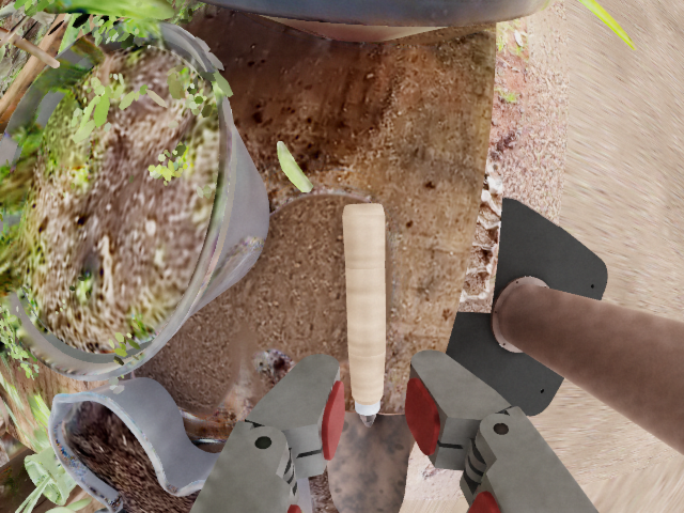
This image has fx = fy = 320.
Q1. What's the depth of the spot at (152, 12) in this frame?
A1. around 0.078 m

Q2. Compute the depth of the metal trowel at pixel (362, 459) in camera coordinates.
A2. around 0.199 m

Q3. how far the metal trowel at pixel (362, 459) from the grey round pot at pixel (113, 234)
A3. around 0.208 m

